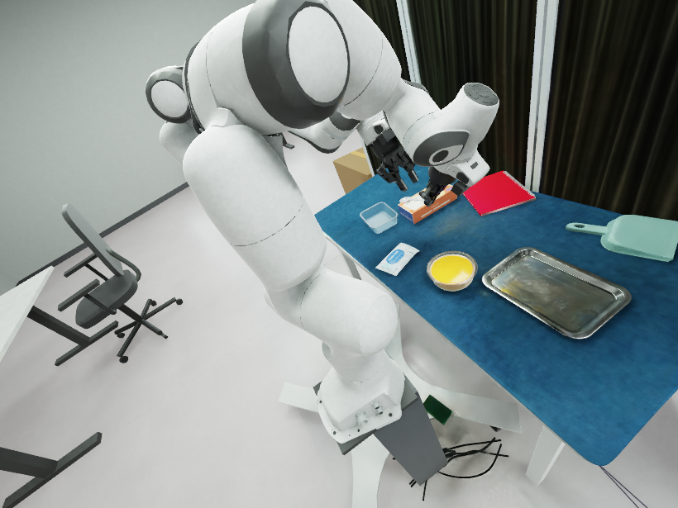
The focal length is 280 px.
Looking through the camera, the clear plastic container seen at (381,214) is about 46.4 inches away.
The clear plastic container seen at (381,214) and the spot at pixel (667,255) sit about 31.1 inches from each other.
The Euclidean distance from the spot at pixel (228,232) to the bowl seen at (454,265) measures 26.6 inches.
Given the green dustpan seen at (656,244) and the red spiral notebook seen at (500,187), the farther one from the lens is the red spiral notebook.
